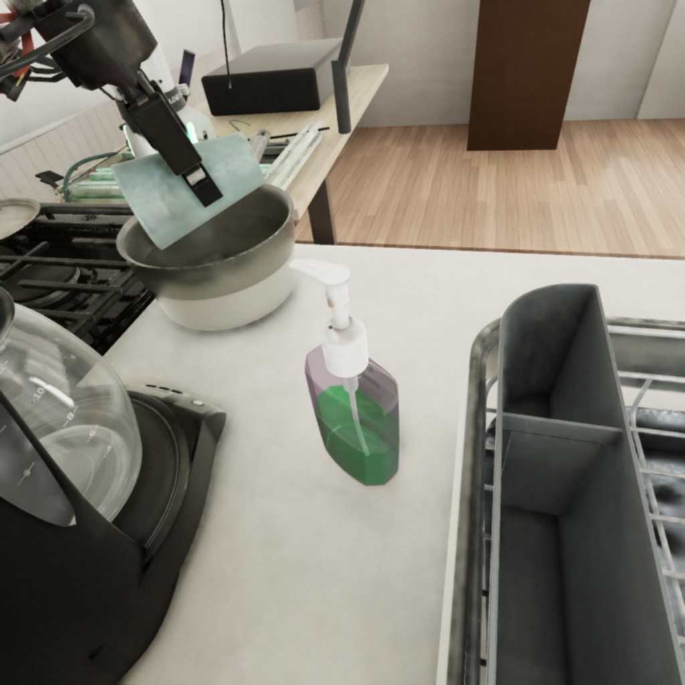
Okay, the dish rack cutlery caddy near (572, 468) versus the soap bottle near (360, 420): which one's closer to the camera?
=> dish rack cutlery caddy
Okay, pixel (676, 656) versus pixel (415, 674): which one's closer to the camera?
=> pixel (676, 656)
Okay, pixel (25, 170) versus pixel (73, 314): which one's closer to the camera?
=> pixel (73, 314)
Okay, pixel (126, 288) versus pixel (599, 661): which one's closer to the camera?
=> pixel (599, 661)
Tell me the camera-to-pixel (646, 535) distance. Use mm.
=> 140
